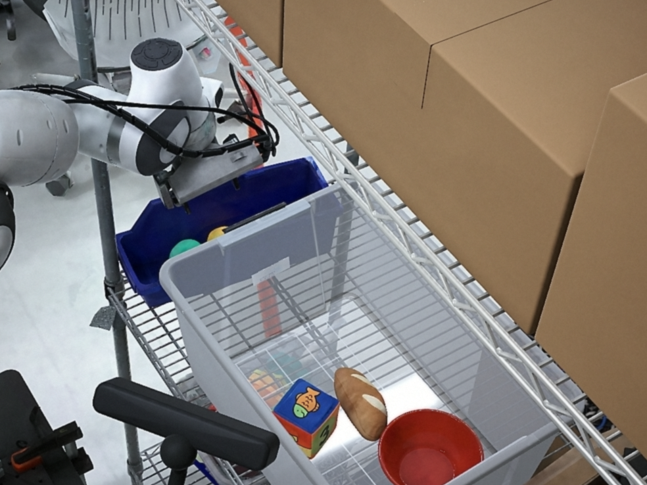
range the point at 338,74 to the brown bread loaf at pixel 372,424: 34 inches
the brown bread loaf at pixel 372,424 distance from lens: 70 inches
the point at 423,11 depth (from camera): 36 inches
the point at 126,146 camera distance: 60 inches
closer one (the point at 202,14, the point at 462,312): The point at 462,312
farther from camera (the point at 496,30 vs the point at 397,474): The point at 397,474
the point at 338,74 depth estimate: 41 inches
